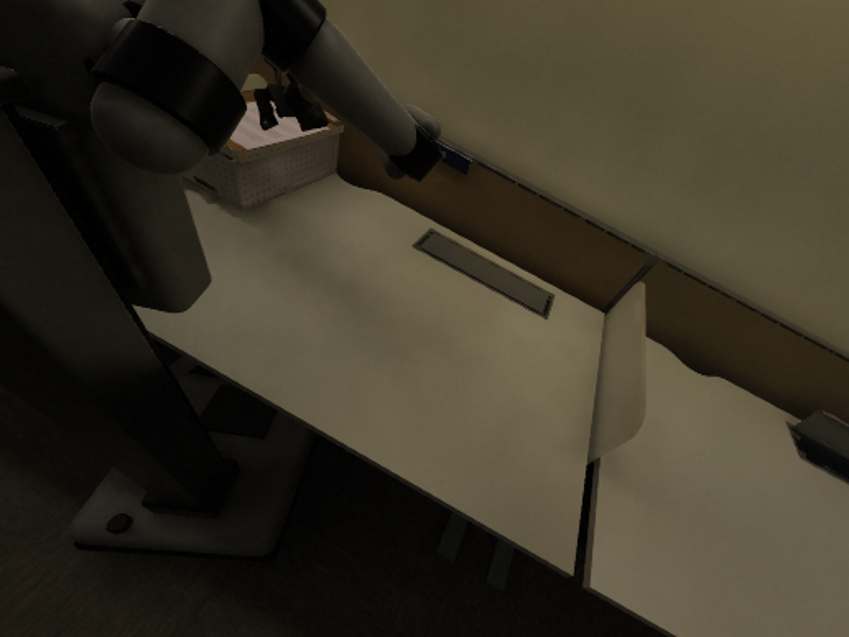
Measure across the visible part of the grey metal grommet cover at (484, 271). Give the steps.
Actual size: about 45.3 cm
Edges: (427, 240), (545, 304)
Size in the image = sqrt((545 - 427)^2 + (304 - 240)^2) = 134 px
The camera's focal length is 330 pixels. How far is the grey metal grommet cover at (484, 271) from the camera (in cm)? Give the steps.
Depth = focal length * actual size / size in the image = 330 * 45.3 / 134 = 111.6 cm
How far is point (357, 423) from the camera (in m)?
0.657
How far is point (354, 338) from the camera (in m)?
0.780
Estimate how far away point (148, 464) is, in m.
0.624
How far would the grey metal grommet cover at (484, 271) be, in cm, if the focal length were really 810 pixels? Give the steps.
Depth = focal length * actual size / size in the image = 810 * 45.3 / 134 = 273.8 cm
